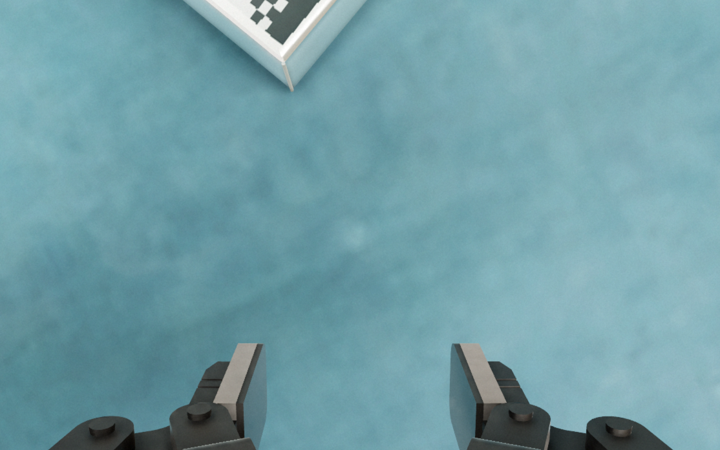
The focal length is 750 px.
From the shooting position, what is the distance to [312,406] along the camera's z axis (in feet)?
1.069

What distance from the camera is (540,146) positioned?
1.088 ft

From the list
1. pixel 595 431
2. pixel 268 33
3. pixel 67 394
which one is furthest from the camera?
pixel 67 394

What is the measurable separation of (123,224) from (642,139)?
0.232 meters

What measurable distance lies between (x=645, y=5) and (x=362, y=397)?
0.703 feet

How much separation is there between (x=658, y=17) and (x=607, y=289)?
12.3 cm

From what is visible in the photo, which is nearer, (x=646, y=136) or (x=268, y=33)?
(x=268, y=33)

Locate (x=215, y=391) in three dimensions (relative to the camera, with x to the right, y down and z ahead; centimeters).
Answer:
(-3.4, 3.9, 17.6)

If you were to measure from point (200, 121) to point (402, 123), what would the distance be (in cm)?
8.9

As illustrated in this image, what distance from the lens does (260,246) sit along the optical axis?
0.328 m

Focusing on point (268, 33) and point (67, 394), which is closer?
point (268, 33)

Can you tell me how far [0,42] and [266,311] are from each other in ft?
0.547

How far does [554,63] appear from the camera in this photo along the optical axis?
0.333 metres

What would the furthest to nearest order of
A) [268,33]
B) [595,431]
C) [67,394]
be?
1. [67,394]
2. [268,33]
3. [595,431]

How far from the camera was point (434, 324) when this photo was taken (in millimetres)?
328

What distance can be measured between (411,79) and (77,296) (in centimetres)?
17.4

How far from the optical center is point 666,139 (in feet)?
1.092

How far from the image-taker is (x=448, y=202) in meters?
0.330

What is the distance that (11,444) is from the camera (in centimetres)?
32.3

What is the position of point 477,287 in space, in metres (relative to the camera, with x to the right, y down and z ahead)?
(0.051, 0.027, 0.329)

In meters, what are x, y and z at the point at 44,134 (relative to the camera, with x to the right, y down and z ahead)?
(-0.139, -0.040, 0.327)

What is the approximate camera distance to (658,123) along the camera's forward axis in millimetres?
333
